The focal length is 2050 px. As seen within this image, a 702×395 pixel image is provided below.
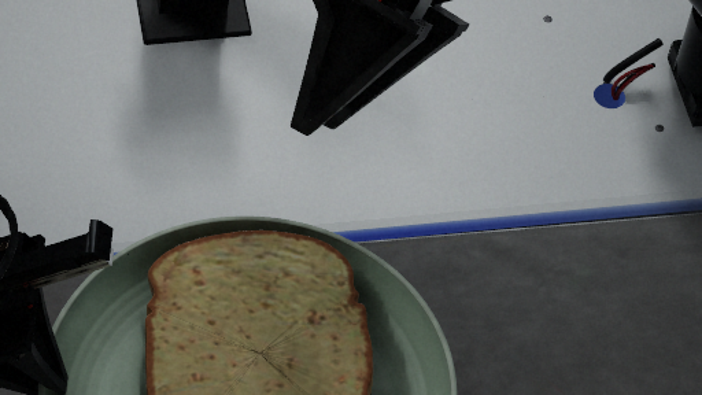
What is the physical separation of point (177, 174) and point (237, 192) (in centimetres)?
3.7

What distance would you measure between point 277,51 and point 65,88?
13.0cm

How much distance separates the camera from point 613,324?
1.136m

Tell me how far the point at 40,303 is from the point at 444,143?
13.36 inches

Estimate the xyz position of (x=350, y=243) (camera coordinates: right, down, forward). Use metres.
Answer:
(0.000, 0.023, 1.017)

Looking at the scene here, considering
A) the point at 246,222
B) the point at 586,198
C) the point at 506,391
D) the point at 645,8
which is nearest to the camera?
the point at 246,222

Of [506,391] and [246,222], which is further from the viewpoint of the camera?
[506,391]

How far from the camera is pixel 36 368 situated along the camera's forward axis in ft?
3.058

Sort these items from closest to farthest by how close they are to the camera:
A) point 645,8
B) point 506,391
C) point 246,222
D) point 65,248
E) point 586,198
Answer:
1. point 65,248
2. point 246,222
3. point 506,391
4. point 586,198
5. point 645,8

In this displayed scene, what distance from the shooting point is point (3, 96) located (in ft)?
3.930

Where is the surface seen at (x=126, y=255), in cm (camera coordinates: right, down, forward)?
(-11.0, 2.9, 100.5)

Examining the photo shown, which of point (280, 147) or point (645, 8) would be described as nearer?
point (280, 147)

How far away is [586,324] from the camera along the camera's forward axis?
1135 mm

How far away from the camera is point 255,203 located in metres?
1.166

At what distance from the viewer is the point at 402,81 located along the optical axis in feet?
4.031

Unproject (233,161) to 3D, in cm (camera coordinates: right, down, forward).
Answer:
(-6.8, -2.1, 118.3)

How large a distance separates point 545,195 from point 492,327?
9.8 cm

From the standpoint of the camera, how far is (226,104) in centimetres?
120.7

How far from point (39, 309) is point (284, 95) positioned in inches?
12.33

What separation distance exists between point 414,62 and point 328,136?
21.6 cm

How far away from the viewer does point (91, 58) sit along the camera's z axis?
1220mm

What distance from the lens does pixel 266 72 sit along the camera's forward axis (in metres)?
1.225
